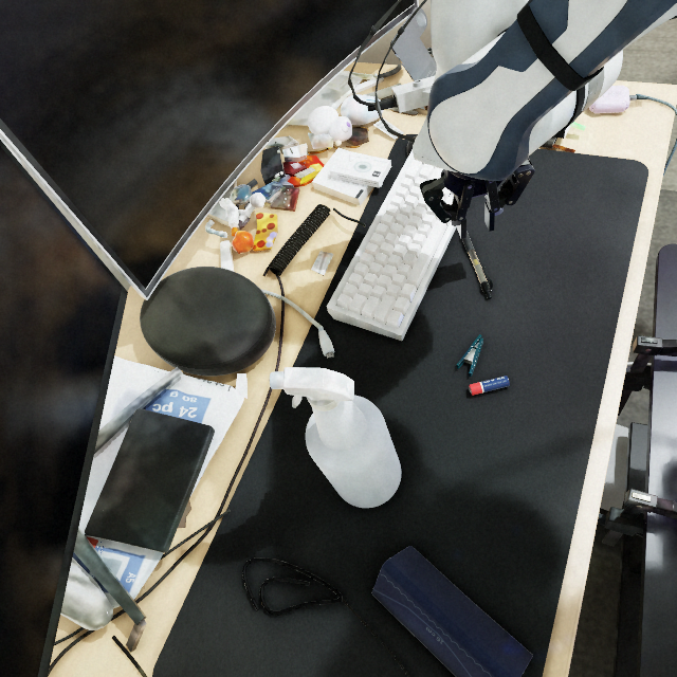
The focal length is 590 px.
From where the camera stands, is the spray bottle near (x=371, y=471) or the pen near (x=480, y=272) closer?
the spray bottle
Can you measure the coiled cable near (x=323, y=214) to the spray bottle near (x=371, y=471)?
485 mm
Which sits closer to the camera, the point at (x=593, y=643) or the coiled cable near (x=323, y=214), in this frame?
the coiled cable near (x=323, y=214)
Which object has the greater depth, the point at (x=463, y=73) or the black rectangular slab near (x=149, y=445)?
the black rectangular slab near (x=149, y=445)
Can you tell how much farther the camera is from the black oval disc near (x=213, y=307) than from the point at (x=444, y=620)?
260 mm
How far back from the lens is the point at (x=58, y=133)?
642 mm
